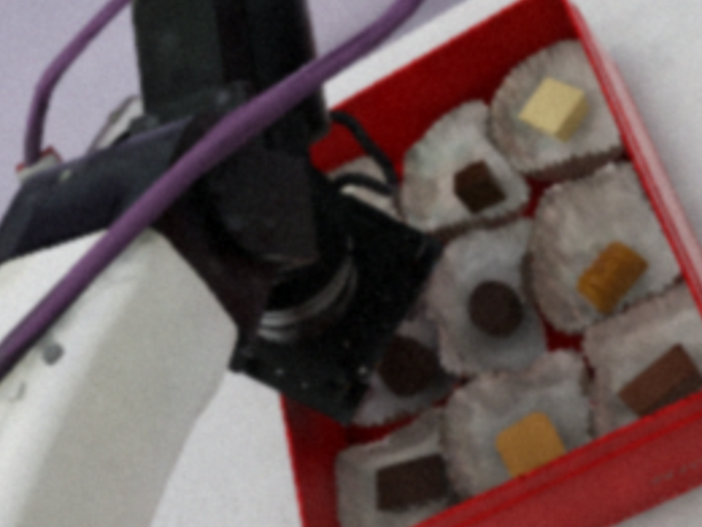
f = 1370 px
Depth comparison between the spot at pixel column 39, row 195 and the spot at pixel column 533, row 104: which is farther?
Answer: the spot at pixel column 533, row 104
Depth comparison between the spot at pixel column 233, row 206 and the red box seen at column 616, row 490: which is farther?
Answer: the red box seen at column 616, row 490
Depth comparison between the caramel chocolate seen at column 608, row 285 and the spot at pixel column 76, row 206: which is farther?
Answer: the caramel chocolate seen at column 608, row 285
Depth comparison between the spot at pixel column 600, row 141 and the spot at pixel column 611, row 477: which is farther?
Answer: the spot at pixel column 600, row 141
Is the spot at pixel column 476, row 277 at less than 200 cm from the camera?
Answer: yes
Judging from the image, how far is the red box seen at column 616, row 490 from the caramel chocolate seen at column 608, row 285?
Answer: about 10.4 cm
How far would I have to move to get from the spot at pixel column 533, row 104 to the spot at pixel column 600, row 141 in a straight line?
Answer: about 4.2 cm
